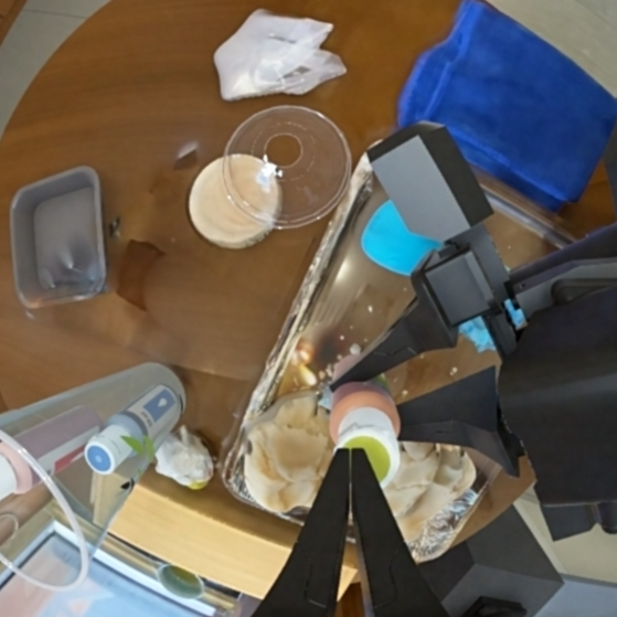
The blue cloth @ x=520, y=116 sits 25.3 cm from the camera.
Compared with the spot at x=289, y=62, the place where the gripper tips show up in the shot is lower.
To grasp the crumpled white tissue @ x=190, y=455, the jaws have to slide left.
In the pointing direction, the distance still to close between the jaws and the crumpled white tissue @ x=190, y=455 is 8.2 cm.
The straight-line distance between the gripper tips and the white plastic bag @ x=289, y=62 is 26.7 cm.
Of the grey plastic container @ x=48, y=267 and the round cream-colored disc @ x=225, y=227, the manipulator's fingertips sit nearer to the round cream-colored disc.
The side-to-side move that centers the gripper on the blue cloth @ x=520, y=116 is 12.8 cm right.
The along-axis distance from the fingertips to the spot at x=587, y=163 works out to 21.5 cm.
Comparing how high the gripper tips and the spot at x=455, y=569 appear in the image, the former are higher.
